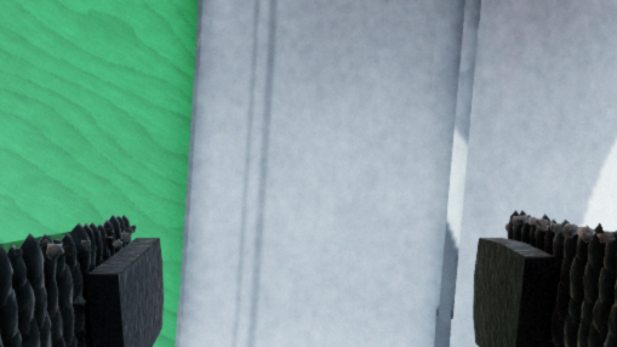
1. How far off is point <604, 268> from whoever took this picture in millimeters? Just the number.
65
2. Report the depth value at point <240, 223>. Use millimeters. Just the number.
197
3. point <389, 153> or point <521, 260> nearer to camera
point <521, 260>
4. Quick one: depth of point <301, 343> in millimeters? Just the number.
200
